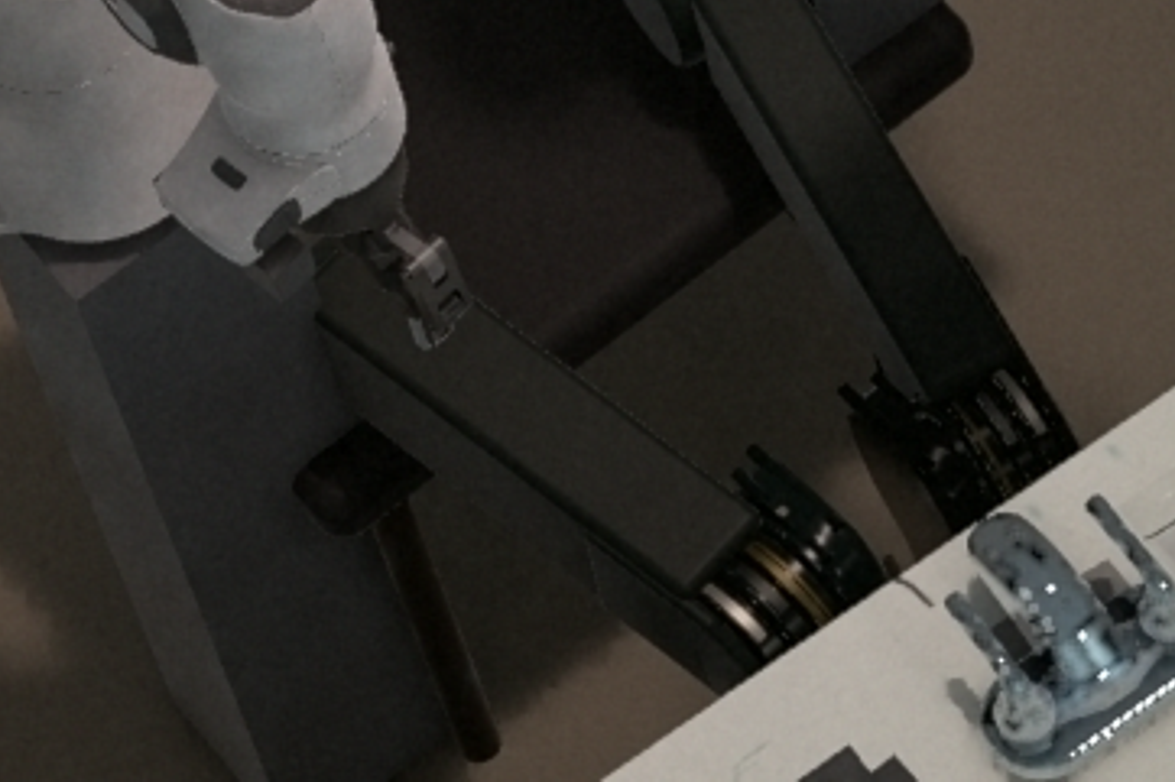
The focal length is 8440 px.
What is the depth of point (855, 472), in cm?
551.9
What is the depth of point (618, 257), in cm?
514.6
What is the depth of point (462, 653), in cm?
534.3
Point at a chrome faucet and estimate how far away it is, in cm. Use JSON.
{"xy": [1166, 624], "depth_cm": 456.2}
